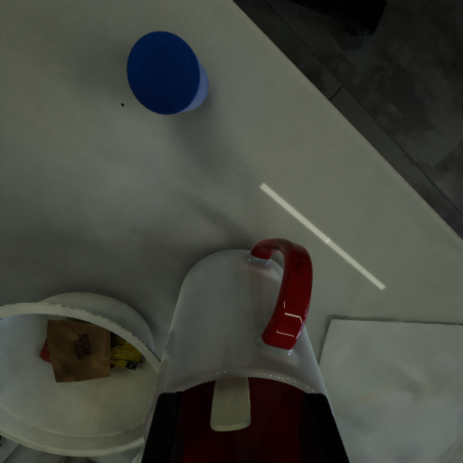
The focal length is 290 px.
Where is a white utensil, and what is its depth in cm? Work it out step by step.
Location: (233, 401)
Edges: (212, 404), (249, 404)
Apparent size = 249 - 212 = 37 px
Physical size ~ 1.3 cm
Distance from the camera = focal length * physical size / apparent size = 290 * 1.3 / 37 = 10.2 cm
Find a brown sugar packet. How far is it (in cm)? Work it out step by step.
Location: (87, 357)
Edges: (48, 350), (110, 350)
Apparent size = 110 - 48 = 62 px
Physical size ~ 4.6 cm
Distance from the camera = focal length * physical size / apparent size = 290 * 4.6 / 62 = 21.5 cm
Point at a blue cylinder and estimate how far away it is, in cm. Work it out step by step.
Location: (179, 88)
Edges: (134, 95), (195, 55)
Apparent size = sqrt((195 - 134)**2 + (95 - 55)**2) = 73 px
Physical size ~ 3.0 cm
Distance from the camera = focal length * physical size / apparent size = 290 * 3.0 / 73 = 11.9 cm
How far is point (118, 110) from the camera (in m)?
0.176
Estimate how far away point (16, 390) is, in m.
0.230
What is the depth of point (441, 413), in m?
0.292
